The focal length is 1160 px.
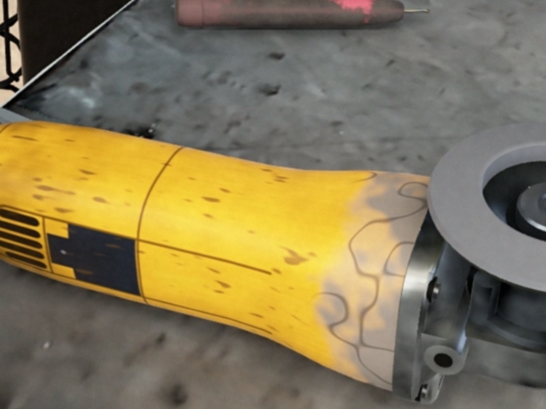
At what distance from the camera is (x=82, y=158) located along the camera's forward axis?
1.554 ft

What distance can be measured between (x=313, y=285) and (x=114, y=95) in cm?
22.5

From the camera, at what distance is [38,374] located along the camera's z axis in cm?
47.2

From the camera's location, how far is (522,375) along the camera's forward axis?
0.429 metres

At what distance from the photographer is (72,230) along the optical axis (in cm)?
46.7

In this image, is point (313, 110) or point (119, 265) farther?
point (313, 110)

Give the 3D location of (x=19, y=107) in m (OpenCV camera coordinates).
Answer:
(-0.130, -0.050, 0.600)

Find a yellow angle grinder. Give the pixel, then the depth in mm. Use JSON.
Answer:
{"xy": [459, 280], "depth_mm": 430}

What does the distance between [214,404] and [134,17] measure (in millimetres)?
285

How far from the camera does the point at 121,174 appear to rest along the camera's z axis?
1.529 feet

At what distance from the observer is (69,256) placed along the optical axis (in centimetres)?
47.6

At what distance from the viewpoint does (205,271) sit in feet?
1.490

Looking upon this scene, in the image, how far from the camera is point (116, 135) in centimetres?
48.8

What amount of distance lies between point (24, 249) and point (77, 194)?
0.040 m

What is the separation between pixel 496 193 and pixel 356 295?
6.3cm

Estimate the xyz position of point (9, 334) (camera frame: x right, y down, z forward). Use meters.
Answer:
(-0.109, 0.054, 0.487)

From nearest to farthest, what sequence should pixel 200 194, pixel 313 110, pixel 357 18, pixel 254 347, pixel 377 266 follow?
pixel 377 266 → pixel 200 194 → pixel 254 347 → pixel 313 110 → pixel 357 18

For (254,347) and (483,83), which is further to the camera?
(483,83)
